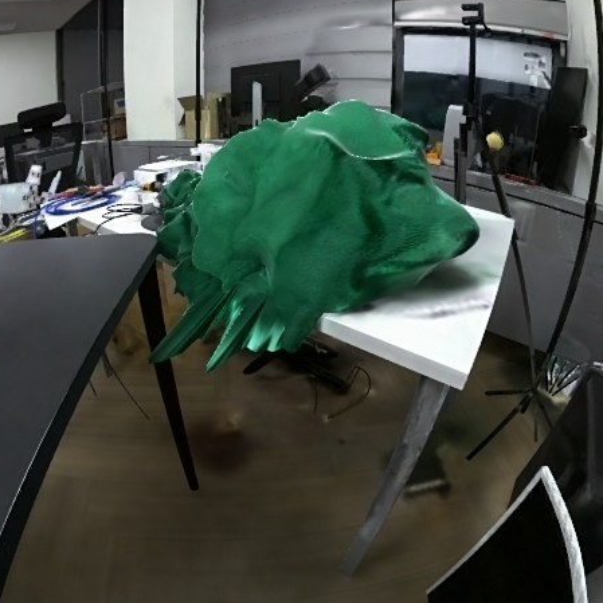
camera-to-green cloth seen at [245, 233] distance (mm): 428
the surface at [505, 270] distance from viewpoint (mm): 1346
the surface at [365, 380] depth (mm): 1401
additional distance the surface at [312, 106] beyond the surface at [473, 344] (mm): 1201
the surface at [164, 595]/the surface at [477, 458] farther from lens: surface at [477, 458]
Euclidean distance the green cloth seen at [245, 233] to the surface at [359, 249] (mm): 140
